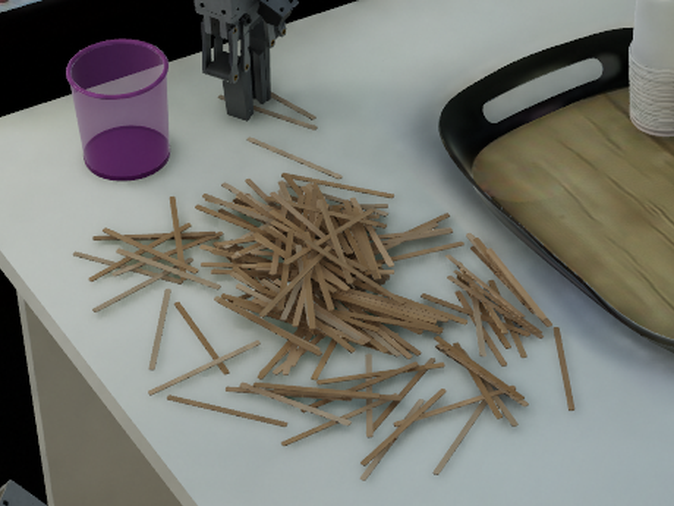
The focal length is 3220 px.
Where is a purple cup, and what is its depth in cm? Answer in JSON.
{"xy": [136, 132], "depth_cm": 286.8}
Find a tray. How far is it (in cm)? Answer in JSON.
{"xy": [617, 217], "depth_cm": 283.6}
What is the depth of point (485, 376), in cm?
266.5
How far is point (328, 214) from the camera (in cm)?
280.6
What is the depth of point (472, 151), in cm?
290.4
